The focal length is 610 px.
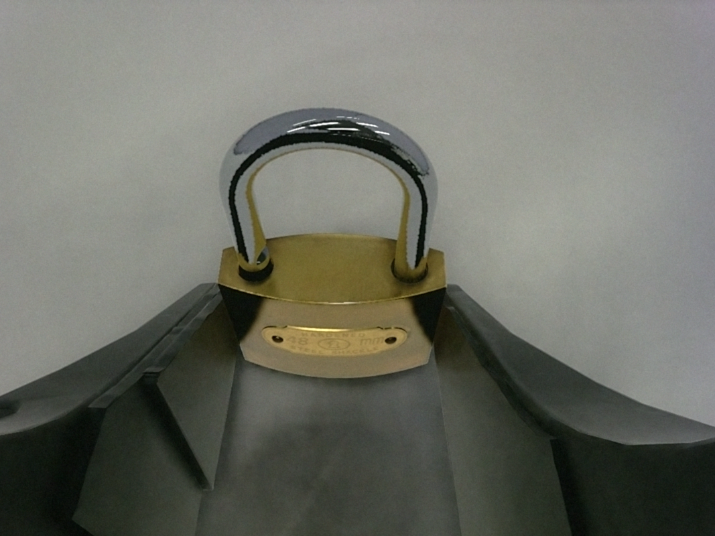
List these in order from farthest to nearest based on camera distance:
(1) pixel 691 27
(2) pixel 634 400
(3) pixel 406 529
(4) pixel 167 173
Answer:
1. (1) pixel 691 27
2. (4) pixel 167 173
3. (3) pixel 406 529
4. (2) pixel 634 400

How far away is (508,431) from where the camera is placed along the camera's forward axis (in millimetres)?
87

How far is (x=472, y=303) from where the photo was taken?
13.1cm

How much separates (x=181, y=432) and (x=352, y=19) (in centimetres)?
16.5

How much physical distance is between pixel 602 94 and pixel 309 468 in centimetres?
16.8

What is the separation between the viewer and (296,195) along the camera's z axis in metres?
0.188

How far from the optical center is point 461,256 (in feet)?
0.622

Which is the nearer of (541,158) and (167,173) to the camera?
(167,173)

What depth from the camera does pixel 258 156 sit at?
0.314 ft

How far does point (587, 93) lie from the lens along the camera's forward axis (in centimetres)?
22.3

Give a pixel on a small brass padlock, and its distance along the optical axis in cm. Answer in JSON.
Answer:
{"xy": [340, 288], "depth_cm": 12.5}

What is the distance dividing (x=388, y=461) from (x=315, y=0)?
16.0 cm

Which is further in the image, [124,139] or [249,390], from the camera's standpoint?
[124,139]

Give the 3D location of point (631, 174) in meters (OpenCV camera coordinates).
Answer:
(0.095, -0.032, 0.212)

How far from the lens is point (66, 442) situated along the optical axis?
0.074 m

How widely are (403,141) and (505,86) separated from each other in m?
0.138

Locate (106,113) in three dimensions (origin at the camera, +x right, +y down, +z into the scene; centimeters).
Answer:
(-7.8, -4.8, 18.8)

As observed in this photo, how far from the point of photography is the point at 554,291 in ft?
0.624
